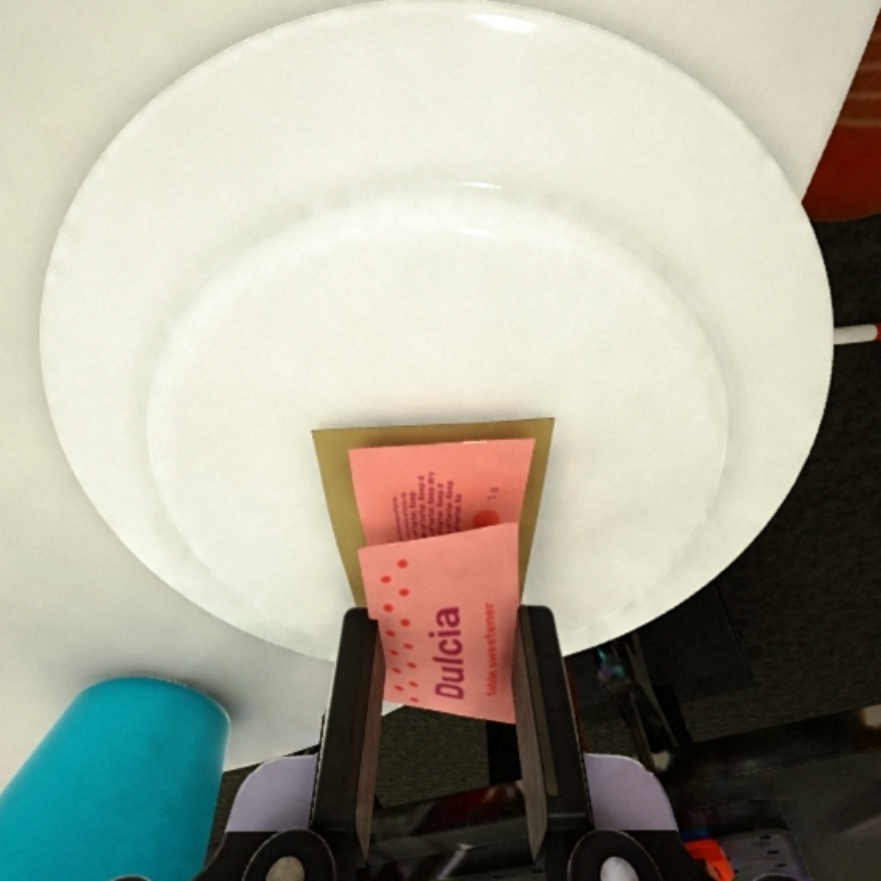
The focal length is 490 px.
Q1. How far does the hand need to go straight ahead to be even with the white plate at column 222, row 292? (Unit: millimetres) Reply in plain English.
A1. About 25 millimetres, forward only.

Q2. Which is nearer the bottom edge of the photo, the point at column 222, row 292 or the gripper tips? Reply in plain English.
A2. The gripper tips are nearer the bottom of the photo than the point at column 222, row 292.

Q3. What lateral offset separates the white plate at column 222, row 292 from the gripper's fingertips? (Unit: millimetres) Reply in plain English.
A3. Looks like 41 millimetres left.

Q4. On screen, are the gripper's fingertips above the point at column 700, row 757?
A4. Yes.

